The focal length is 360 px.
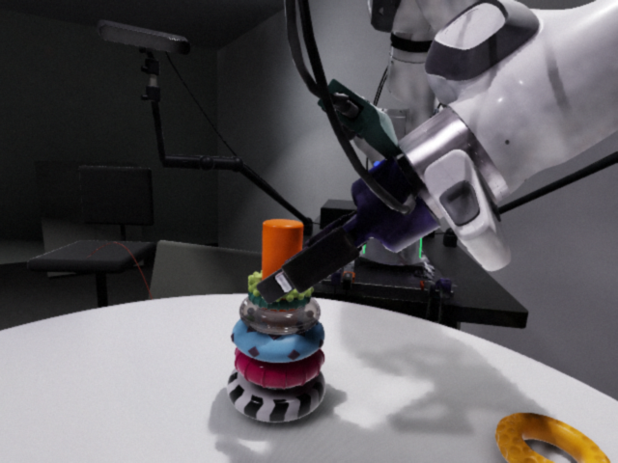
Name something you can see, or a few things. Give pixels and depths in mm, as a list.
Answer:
- blue ring (275, 348): 335 mm
- orange ring (575, 440): 325 mm
- office chair (118, 254): 1927 mm
- clear ring (280, 321): 336 mm
- dark green ring (257, 301): 350 mm

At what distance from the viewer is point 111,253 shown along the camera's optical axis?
6.366ft

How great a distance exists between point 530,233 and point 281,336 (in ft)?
5.426

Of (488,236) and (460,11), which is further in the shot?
(460,11)

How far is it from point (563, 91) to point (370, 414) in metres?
0.328

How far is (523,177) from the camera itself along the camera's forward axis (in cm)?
27.1

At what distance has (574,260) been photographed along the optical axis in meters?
1.504

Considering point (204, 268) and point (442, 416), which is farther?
point (204, 268)

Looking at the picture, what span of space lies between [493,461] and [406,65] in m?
0.700

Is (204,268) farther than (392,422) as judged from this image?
Yes

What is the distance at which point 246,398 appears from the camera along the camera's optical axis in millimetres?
351

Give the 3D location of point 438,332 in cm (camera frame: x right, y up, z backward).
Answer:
(20.3, -15.8, -56.8)

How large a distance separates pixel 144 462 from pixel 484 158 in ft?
1.182

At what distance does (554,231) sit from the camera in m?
1.556

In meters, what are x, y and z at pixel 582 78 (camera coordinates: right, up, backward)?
(0.173, 0.097, -0.230)

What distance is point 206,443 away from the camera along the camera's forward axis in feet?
1.068

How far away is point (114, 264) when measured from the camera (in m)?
1.787

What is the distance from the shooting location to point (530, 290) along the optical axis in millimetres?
1656
